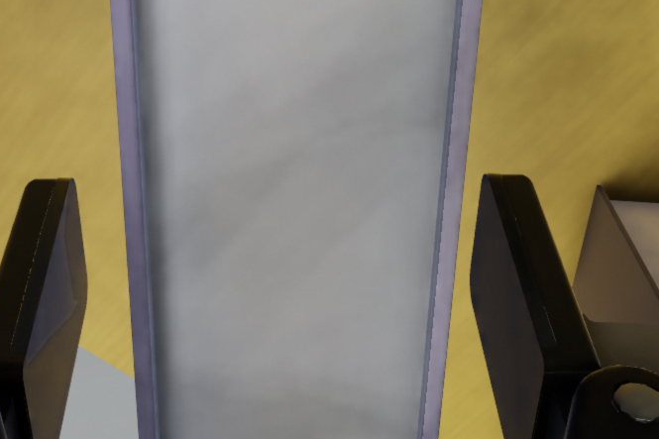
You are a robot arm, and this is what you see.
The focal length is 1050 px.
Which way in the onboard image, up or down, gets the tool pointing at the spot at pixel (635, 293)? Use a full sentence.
Aiming the end effector at the spot at pixel (635, 293) requires, in the camera image, a move down.
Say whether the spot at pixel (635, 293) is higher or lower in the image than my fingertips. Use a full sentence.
The spot at pixel (635, 293) is lower in the image.
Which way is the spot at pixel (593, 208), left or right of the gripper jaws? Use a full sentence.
From the hand's current position, the spot at pixel (593, 208) is to the right.
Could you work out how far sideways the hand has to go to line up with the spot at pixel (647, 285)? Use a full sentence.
The lateral offset of the spot at pixel (647, 285) from the gripper fingertips is 12.0 centimetres to the right.
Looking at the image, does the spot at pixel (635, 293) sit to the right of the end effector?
Yep.
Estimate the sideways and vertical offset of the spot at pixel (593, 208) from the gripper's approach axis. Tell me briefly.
Go 12.1 centimetres to the right and 14.2 centimetres down.
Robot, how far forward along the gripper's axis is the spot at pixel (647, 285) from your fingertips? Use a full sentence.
In the gripper's forward direction, the gap from the tips to the spot at pixel (647, 285) measures 13.6 centimetres.
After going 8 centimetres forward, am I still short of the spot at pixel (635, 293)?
Yep.
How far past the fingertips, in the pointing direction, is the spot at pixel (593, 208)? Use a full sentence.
The spot at pixel (593, 208) lies ahead of the gripper tips, along the gripper axis, by 19.4 centimetres.
